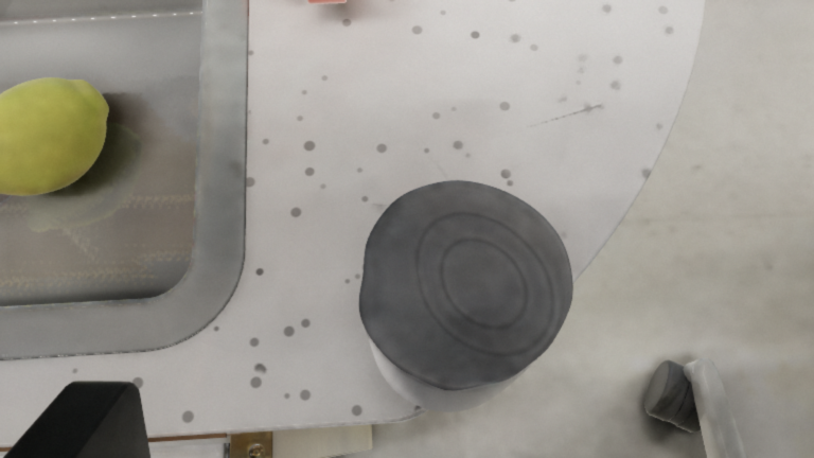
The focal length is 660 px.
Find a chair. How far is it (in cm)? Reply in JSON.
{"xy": [695, 403], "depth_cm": 65.3}
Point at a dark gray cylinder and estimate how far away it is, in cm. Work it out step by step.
Position in the image: (453, 245)
Edges: (378, 367), (535, 210)
Size in the image = sqrt((535 - 378)**2 + (367 - 210)**2) = 222 px
Real size ~ 4.6 cm
Depth = focal length * real size / size in the image = 660 * 4.6 / 222 = 13.7 cm
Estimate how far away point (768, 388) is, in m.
0.729
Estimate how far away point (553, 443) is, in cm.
71.1
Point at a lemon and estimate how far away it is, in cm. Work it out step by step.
Position in the image: (66, 137)
Edges: (54, 77), (54, 190)
Size in the image = 190 - 77 = 113 px
Real size ~ 4.3 cm
Depth = focal length * real size / size in the image = 660 * 4.3 / 113 = 25.1 cm
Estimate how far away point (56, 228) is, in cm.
26.9
